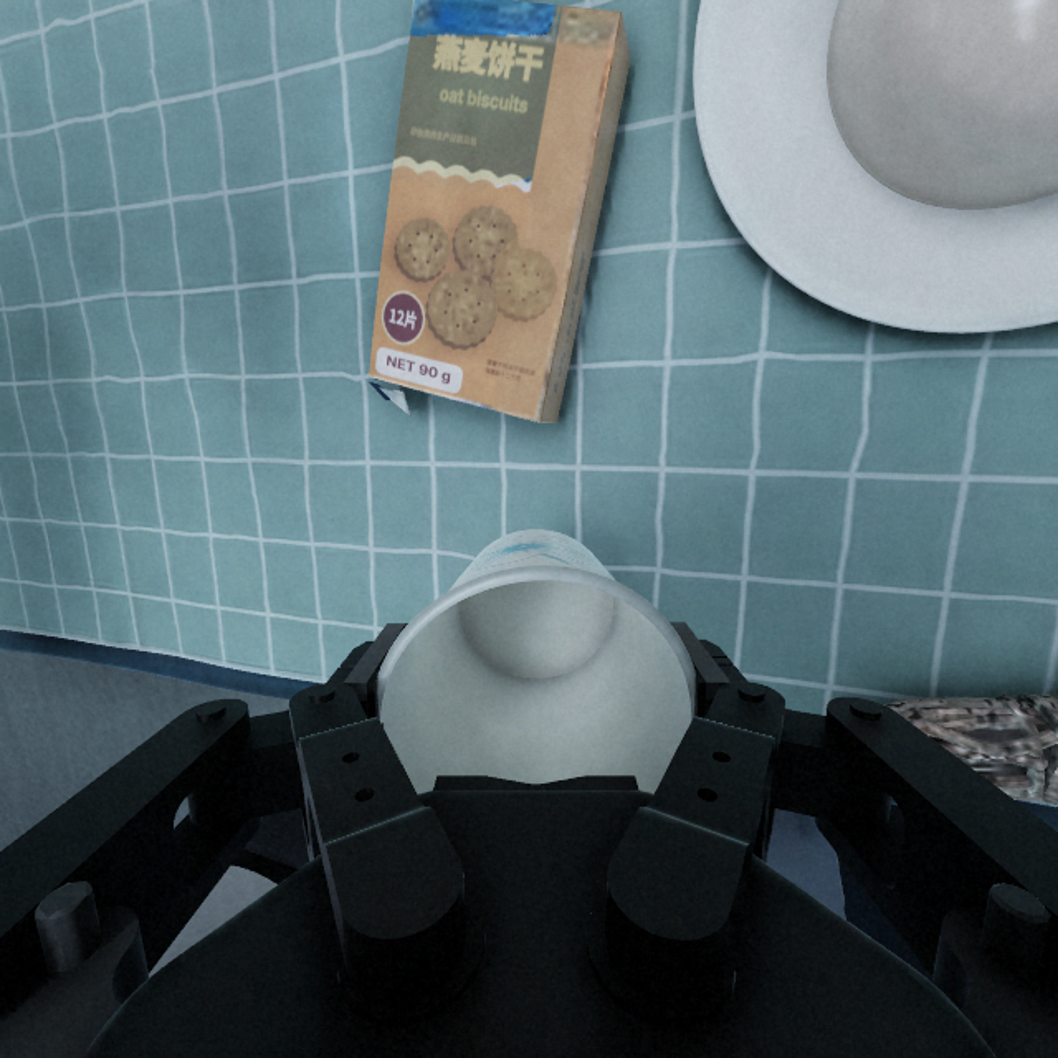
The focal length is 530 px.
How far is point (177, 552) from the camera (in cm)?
34.6
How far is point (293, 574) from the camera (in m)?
0.32
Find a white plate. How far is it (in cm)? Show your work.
Position in the image: (797, 189)
Endpoints: (695, 38), (1023, 327)
Size in the image = sqrt((1023 - 695)^2 + (327 - 38)^2) = 437 px
Real size ≈ 15.9 cm
Distance = focal length * real size / size in the image = 530 * 15.9 / 437 = 19.3 cm
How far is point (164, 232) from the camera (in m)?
0.30
